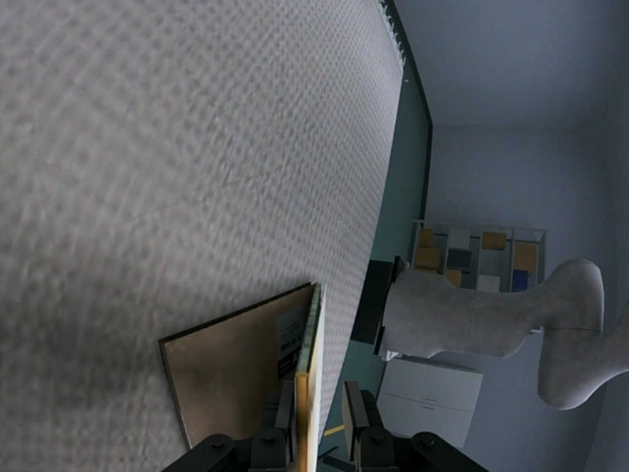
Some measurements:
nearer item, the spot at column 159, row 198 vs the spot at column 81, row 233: the spot at column 81, row 233
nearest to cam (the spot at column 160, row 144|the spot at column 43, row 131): the spot at column 43, row 131
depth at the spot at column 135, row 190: 5 inches
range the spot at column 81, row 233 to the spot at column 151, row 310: 2 inches
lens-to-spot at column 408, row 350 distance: 18 inches
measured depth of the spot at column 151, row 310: 5 inches
